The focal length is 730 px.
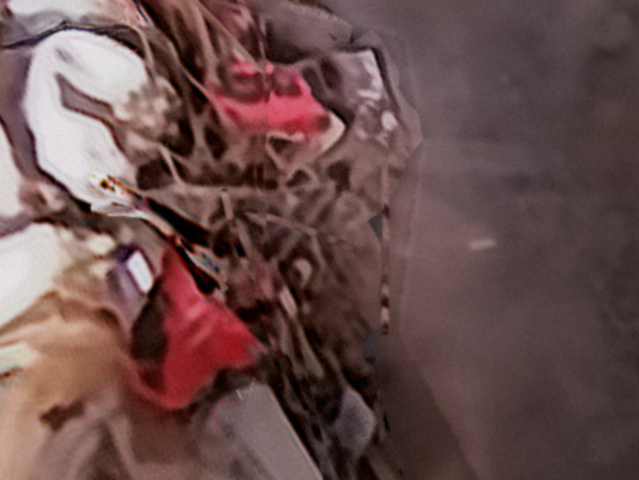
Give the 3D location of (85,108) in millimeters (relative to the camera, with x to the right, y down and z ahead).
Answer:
(-137, -76, 427)

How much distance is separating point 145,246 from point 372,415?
0.160 meters

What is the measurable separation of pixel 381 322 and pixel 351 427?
0.075m

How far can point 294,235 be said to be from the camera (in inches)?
17.90

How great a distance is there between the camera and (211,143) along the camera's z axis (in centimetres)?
45.5

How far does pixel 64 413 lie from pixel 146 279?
0.079 m

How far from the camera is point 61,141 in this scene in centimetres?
42.9

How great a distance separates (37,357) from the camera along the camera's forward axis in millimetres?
331

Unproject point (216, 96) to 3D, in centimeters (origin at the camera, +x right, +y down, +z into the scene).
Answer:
(-6.7, -9.1, 47.3)

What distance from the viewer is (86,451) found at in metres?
0.328

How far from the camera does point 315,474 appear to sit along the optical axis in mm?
376

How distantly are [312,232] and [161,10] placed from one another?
0.204 meters

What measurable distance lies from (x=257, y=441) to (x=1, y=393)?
129 millimetres

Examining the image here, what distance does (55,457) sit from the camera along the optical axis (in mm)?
309

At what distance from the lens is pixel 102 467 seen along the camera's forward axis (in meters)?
0.329

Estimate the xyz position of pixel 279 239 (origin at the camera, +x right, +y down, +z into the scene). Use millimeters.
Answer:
(-25, 0, 448)

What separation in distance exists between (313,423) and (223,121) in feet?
0.652

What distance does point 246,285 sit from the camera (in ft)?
1.368
